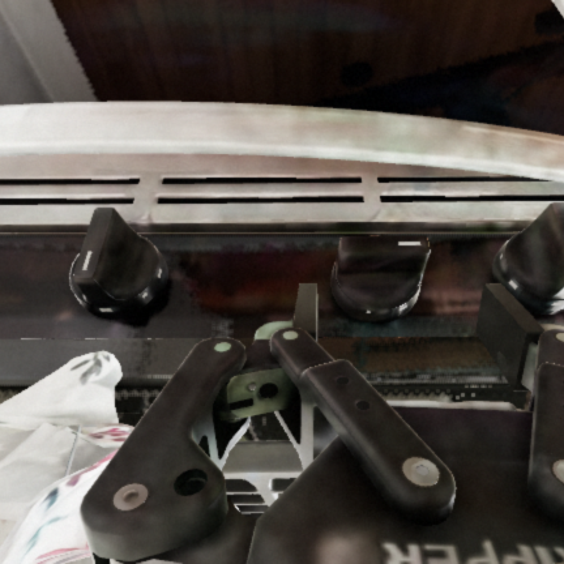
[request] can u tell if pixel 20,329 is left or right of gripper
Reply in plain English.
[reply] With respect to the fingers, pixel 20,329 is located on the left.
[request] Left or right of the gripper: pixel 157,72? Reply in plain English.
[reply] In this image, pixel 157,72 sits on the gripper's left.
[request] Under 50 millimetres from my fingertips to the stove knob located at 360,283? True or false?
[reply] False.
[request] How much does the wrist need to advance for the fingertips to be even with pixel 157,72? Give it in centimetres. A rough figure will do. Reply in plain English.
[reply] Ignoring sideways offset, pixel 157,72 is ahead of the fingertips along the approach axis by 27 centimetres.
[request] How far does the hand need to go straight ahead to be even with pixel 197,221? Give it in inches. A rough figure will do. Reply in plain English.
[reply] Moving straight along its axis, the tool tip reaches the level of pixel 197,221 after 5 inches.
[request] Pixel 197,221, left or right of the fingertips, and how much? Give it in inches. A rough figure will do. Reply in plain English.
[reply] To be in line with pixel 197,221, the fingertips should slide 4 inches to the left.
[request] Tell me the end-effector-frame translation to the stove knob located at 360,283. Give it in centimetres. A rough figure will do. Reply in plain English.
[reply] The fingertips will meet the stove knob located at 360,283 after a gripper-frame move of 1 centimetre to the left, 2 centimetres down and 6 centimetres forward.
